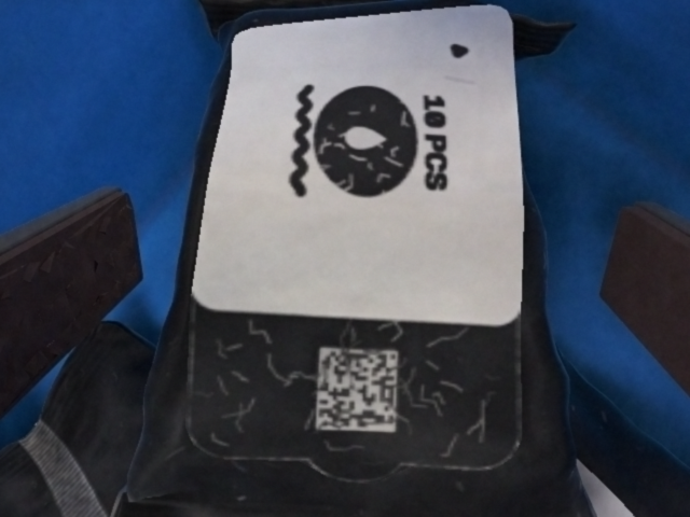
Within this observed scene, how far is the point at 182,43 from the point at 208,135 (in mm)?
54

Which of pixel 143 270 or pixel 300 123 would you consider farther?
pixel 143 270

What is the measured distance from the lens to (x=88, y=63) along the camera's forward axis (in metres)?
0.11

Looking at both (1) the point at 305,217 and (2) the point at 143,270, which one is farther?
(2) the point at 143,270

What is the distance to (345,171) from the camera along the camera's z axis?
0.274 ft

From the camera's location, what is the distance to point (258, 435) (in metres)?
0.08

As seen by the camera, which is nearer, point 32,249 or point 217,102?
point 32,249

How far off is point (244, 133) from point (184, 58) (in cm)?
5.9

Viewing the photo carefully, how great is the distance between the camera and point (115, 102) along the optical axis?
0.12 metres

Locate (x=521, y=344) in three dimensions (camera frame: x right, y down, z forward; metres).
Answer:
(0.030, 0.015, 0.082)

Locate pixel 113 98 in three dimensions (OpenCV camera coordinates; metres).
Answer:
(-0.059, -0.041, 0.123)

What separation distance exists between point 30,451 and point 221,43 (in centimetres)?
11.8

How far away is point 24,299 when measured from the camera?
0.220 feet

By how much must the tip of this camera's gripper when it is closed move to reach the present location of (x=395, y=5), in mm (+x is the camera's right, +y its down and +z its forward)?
(6, -51, 5)

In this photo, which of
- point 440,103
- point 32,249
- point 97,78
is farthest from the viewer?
point 97,78

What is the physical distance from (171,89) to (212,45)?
17mm

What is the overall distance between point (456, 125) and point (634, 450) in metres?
0.08

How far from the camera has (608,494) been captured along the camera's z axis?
9.4 cm

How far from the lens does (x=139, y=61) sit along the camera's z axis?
121 mm

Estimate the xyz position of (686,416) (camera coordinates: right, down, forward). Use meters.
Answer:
(0.084, 0.039, 0.118)

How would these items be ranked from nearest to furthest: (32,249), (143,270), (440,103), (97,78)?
1. (32,249)
2. (440,103)
3. (97,78)
4. (143,270)

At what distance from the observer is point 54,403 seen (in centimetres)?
13.2

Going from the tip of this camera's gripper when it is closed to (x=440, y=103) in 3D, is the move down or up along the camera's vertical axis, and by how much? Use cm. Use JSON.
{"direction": "up", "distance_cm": 2.6}

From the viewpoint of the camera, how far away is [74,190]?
133 mm

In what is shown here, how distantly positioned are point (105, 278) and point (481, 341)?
0.07m

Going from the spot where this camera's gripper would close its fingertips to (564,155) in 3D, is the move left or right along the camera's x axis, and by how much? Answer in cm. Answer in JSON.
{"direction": "right", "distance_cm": 5.3}

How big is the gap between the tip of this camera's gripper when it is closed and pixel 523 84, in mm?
70
